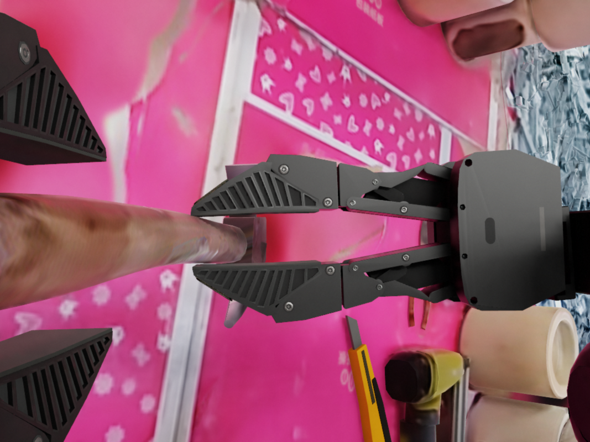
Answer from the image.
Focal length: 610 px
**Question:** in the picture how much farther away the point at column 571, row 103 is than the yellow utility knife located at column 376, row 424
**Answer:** About 42.3 centimeters.

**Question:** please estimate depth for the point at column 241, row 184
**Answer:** 30.9 centimeters from the camera.

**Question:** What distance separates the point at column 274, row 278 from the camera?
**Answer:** Maybe 30.8 centimeters.

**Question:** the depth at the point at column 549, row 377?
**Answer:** Close to 80.0 centimeters.

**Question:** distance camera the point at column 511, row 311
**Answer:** It's 86.6 centimeters away.

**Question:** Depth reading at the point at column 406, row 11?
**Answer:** Somewhere near 80.9 centimeters.

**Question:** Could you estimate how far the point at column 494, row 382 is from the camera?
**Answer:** It's about 86.4 centimeters away.

